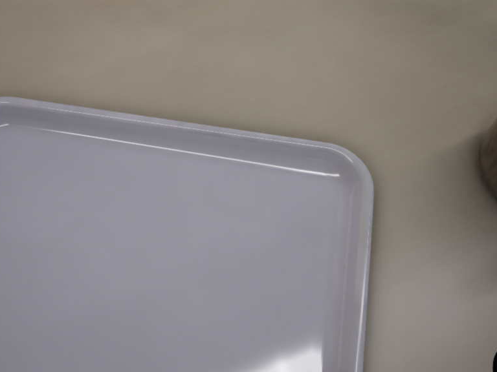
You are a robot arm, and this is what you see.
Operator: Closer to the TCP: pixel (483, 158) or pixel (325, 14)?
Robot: Pixel (483, 158).
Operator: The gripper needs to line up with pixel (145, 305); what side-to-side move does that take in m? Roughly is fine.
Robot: Left by 0.04 m.
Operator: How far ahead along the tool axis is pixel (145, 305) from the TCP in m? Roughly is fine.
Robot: About 0.13 m.
